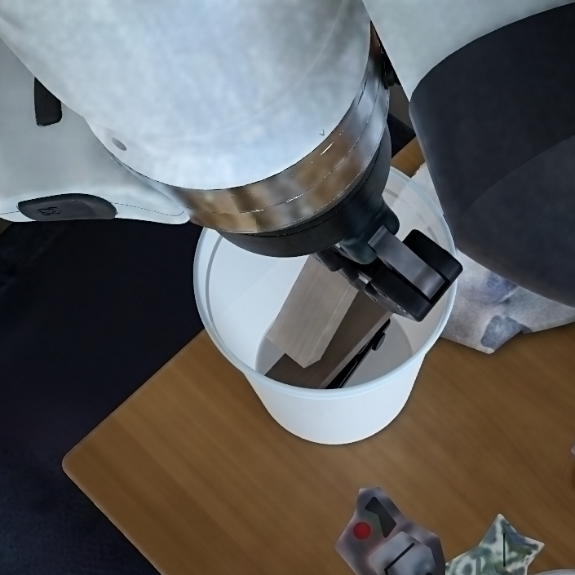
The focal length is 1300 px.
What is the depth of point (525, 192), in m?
0.261
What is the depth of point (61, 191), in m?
0.390
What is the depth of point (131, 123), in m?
0.313
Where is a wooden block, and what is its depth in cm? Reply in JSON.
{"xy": [303, 312], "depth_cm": 60.4}
